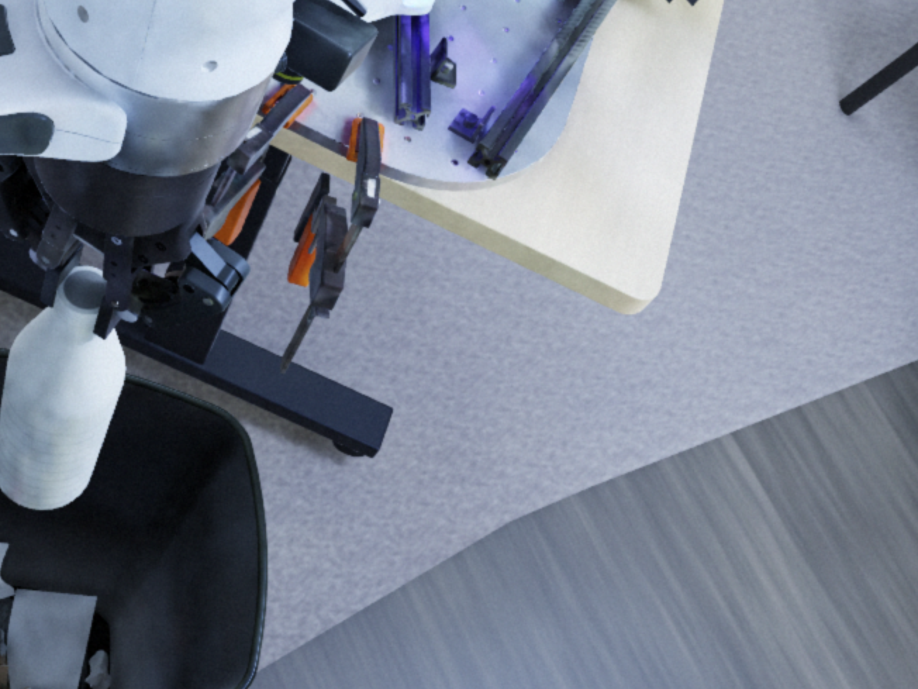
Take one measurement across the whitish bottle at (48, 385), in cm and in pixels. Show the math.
True size ≈ 6.2 cm
Edge pixels: (4, 379), (118, 396)
Size in pixels = √((118 − 4)² + (396 − 379)²) = 115 px
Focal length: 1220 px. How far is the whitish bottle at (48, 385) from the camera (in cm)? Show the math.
Depth = focal length × true size / size in pixels = 1220 × 6.2 / 115 = 65.8 cm
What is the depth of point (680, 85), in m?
1.08
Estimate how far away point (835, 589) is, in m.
1.80
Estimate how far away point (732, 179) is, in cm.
213.6
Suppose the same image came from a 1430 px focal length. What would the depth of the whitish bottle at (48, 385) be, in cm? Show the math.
Depth = focal length × true size / size in pixels = 1430 × 6.2 / 115 = 77.1 cm
